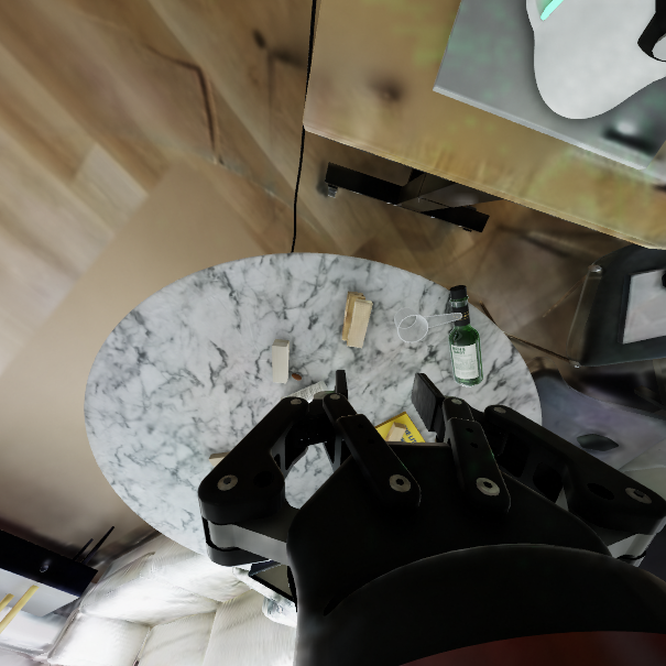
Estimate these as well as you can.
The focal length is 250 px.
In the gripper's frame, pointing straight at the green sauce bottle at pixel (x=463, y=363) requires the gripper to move down.
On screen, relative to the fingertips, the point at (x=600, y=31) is higher.
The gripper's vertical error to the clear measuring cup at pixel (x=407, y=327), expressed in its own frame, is 1 inch down.
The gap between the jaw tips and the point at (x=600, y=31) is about 14 inches.
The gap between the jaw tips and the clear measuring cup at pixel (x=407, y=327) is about 11 inches.
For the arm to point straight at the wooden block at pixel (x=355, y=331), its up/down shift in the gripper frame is 1 inch down.
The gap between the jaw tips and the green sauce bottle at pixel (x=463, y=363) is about 12 inches.
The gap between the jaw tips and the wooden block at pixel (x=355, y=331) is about 9 inches.
